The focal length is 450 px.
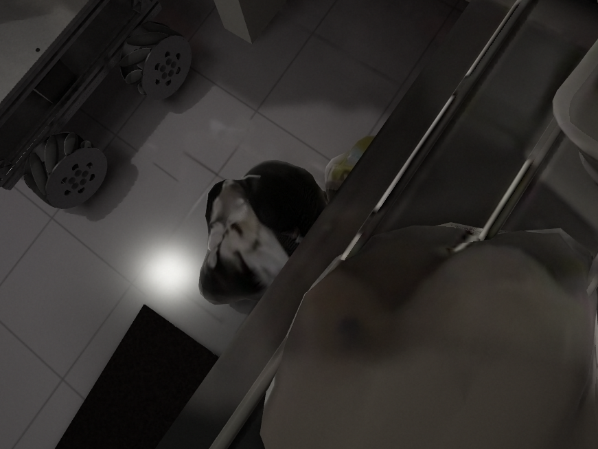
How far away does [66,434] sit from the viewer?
106.1cm

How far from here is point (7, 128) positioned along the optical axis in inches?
43.02

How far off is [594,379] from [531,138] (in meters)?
0.196

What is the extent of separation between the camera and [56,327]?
113.3cm

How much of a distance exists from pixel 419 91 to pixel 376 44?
0.921 meters

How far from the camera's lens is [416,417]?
30.8 centimetres

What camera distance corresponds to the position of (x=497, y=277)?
0.330 meters

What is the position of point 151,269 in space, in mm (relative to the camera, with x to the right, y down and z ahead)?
(-375, 115, 1145)

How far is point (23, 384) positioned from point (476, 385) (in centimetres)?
116.2

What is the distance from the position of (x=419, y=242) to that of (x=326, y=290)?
8.4 centimetres

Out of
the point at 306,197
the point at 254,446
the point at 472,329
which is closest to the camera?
the point at 472,329

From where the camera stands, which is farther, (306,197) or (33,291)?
(33,291)

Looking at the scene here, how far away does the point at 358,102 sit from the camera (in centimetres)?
120.0

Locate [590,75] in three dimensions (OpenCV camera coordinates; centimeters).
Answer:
(19.6, -9.9, 30.0)

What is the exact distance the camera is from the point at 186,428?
0.353 m

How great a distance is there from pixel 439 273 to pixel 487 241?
0.046 m

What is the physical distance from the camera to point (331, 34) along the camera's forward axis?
1256 millimetres

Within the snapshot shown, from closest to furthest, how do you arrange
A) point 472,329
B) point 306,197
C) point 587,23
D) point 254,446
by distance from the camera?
point 472,329, point 254,446, point 587,23, point 306,197

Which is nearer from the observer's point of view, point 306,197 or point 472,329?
point 472,329

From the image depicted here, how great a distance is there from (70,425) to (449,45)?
3.738 ft

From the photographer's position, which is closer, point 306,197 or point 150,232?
point 306,197

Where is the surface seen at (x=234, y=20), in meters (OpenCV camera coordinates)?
(-0.173, -0.547, 1.211)

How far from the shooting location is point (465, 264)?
33.6 cm
